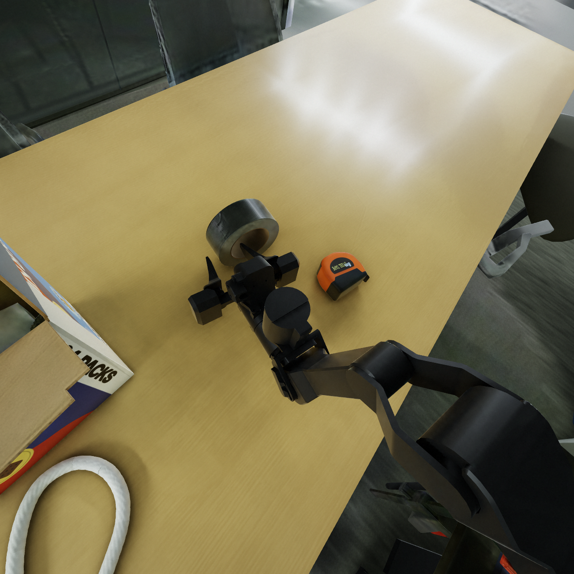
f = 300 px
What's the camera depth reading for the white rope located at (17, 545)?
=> around 35.4 centimeters
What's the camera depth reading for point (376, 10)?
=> around 128.2 centimeters
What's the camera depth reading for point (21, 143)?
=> around 67.6 centimeters
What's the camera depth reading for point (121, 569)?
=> around 36.9 centimeters
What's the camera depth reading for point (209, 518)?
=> around 40.5 centimeters
